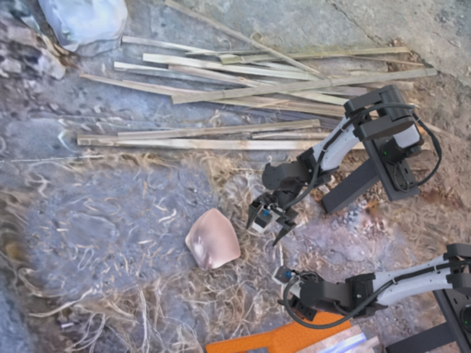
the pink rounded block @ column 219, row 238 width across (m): 0.13
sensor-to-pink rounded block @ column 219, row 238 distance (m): 1.98
